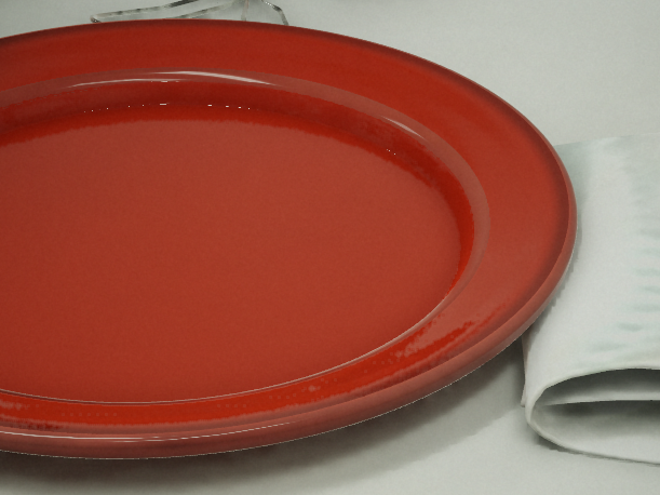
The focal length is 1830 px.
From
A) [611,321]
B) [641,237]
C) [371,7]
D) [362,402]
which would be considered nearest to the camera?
[362,402]

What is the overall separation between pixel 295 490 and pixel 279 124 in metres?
0.198

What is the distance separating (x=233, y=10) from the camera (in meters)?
0.746

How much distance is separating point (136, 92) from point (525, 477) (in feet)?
0.791

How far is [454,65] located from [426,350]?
22.8 cm

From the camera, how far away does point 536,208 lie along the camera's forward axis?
1.839ft

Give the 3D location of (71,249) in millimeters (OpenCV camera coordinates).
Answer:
(-80, 1, 569)

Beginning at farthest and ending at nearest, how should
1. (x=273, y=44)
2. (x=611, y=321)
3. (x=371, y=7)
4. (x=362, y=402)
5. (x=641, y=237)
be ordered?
(x=371, y=7)
(x=273, y=44)
(x=641, y=237)
(x=611, y=321)
(x=362, y=402)

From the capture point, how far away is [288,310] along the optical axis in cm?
53.8

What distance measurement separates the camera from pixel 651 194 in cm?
55.8

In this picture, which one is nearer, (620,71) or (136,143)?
(136,143)

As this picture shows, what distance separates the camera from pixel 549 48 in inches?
28.09

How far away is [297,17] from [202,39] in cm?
8.2

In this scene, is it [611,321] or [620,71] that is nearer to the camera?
[611,321]

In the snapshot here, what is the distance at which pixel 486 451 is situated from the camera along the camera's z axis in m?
0.490

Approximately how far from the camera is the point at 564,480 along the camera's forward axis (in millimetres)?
479

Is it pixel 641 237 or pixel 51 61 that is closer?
pixel 641 237

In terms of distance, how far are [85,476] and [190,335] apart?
6.2cm

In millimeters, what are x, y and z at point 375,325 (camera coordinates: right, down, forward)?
(13, 23, 531)

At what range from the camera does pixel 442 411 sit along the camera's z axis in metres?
0.506

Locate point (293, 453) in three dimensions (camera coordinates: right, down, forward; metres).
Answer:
(-0.010, 0.055, 0.489)

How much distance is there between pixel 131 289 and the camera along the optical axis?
0.548 meters

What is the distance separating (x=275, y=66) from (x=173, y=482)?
218 mm
